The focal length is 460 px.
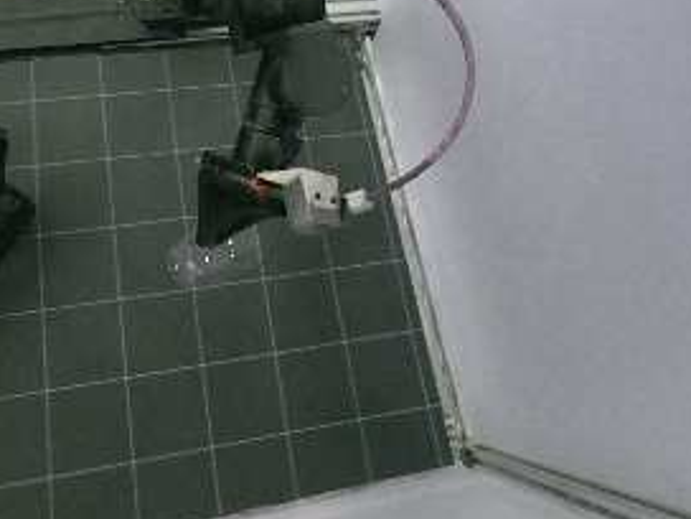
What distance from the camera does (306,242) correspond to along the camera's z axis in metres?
0.696

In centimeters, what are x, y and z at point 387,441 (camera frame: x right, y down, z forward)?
(5.1, 25.3, 67.0)

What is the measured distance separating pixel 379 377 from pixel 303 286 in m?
0.170

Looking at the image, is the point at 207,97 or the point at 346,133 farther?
the point at 346,133

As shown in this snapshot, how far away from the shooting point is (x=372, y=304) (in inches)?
27.80

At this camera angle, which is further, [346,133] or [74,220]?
[346,133]

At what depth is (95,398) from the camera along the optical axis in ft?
1.857

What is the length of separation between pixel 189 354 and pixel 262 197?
12.81 inches

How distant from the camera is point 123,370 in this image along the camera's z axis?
58.3 centimetres

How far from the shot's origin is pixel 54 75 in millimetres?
636

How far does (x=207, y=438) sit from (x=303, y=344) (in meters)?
0.184

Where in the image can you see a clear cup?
(191,268)

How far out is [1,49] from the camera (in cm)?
61.8

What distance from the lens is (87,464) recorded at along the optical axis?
54.9 cm

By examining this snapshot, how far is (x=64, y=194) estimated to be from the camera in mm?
605

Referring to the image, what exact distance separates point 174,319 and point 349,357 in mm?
258

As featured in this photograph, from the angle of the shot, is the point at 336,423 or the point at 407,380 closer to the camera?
the point at 336,423

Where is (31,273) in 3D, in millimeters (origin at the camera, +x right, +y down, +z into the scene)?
(-441, 21, 571)
